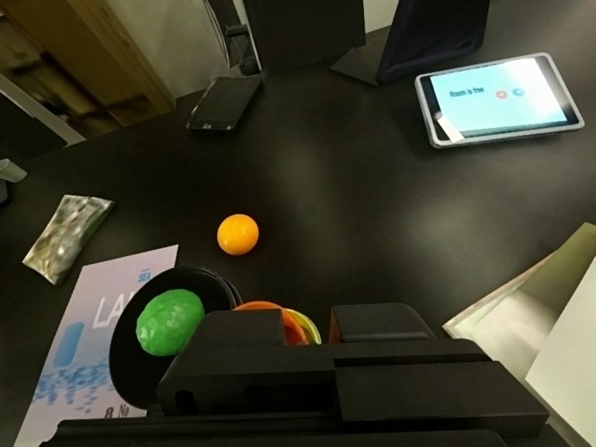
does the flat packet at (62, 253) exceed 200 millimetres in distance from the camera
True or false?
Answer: true
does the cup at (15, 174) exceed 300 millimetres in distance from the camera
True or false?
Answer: true
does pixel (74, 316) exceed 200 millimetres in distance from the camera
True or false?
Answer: true
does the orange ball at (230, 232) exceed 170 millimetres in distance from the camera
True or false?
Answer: true
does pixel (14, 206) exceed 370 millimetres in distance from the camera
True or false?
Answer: true
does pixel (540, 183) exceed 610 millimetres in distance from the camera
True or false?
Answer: false
